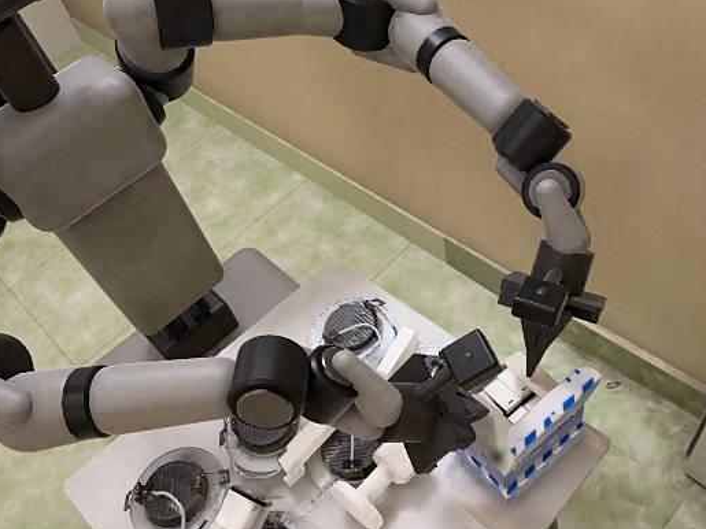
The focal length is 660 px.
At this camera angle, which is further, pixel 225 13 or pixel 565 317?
pixel 225 13

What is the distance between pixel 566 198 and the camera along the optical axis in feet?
2.115

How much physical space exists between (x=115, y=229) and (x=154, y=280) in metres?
0.118

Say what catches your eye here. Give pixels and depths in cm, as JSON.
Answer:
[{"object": "downlight", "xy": [189, 494], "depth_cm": 74.8}, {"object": "white led driver", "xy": [307, 441], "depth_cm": 75.7}]

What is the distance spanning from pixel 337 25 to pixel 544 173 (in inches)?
12.68

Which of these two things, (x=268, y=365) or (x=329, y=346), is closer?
(x=268, y=365)

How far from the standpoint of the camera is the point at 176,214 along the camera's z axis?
3.142ft

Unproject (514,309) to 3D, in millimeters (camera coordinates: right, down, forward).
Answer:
(149, 41, 602)

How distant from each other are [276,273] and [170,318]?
0.409 m

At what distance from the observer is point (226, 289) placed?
56.44 inches

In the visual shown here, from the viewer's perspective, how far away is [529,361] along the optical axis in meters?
0.692

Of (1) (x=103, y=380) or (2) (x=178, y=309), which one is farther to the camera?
(2) (x=178, y=309)

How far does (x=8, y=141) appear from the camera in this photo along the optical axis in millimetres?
742

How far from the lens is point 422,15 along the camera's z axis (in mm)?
762

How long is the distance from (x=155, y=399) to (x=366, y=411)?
18.1 centimetres

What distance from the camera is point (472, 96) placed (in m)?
0.704

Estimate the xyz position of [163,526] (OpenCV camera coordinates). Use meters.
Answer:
(-0.214, 0.298, 0.741)

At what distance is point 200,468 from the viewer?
0.777m
